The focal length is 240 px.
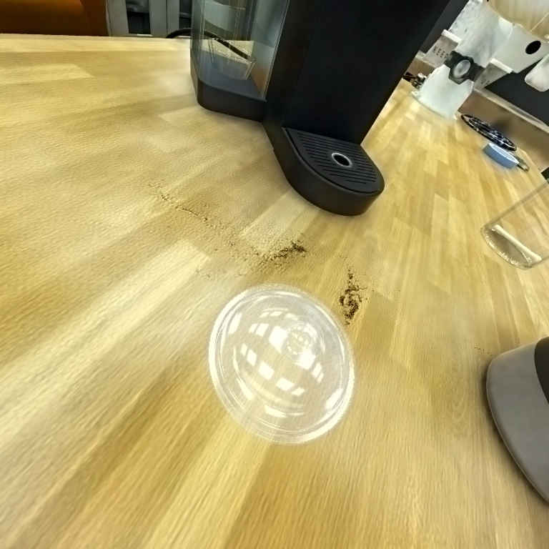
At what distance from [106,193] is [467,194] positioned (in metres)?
0.557

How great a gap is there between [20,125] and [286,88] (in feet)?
0.779

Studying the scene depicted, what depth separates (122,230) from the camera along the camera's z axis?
0.533 feet

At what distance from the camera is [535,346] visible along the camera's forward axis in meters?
0.174

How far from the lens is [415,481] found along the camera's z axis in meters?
0.134

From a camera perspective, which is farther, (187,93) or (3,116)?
(187,93)

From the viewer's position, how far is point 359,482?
12.5 centimetres

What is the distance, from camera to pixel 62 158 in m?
0.180

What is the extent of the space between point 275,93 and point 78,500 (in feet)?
1.186

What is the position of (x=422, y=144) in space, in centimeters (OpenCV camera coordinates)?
(33.4, -29.2, 53.6)

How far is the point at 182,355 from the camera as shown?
0.131m

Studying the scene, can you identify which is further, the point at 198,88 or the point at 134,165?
the point at 198,88

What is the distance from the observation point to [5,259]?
0.129m

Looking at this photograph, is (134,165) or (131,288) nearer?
(131,288)

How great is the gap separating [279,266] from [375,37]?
9.34 inches

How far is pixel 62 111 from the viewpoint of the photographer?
210 millimetres

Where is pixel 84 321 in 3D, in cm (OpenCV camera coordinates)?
(-10.0, 2.5, 12.5)
